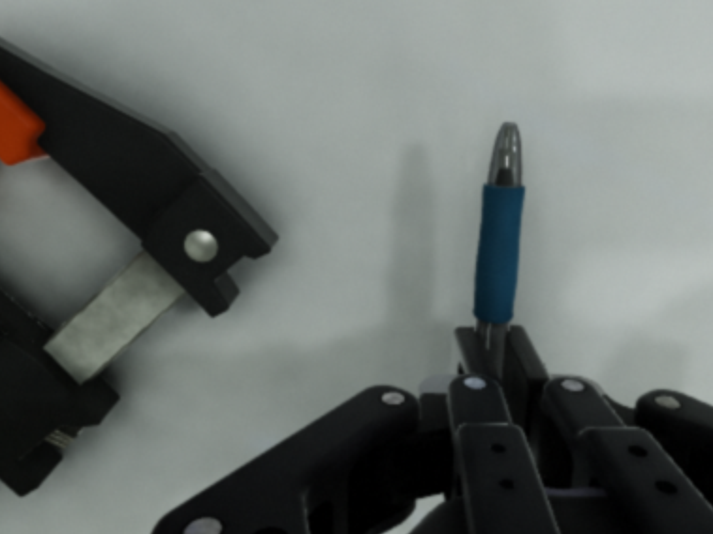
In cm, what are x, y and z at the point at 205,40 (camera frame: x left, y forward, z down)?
(4.4, 16.6, -6.7)

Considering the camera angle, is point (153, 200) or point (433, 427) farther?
point (153, 200)

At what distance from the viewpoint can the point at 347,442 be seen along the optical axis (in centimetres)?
10.3

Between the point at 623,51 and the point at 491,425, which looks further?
the point at 623,51

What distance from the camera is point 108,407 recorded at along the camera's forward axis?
0.628ft

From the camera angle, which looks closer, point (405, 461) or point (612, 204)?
point (405, 461)

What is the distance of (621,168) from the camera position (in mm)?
170

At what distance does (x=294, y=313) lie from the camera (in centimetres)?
18.9

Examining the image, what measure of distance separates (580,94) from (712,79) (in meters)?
0.040

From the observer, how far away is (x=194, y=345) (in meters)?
0.194

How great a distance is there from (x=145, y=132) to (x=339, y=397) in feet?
0.350

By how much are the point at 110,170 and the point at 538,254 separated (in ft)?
0.438

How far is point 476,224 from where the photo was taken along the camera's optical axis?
0.582 feet

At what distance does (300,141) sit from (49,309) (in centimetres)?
10.2

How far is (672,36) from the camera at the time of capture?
158 millimetres

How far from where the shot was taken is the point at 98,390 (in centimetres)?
19.2

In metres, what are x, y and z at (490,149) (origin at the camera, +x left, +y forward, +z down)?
(-0.042, 0.170, -0.037)
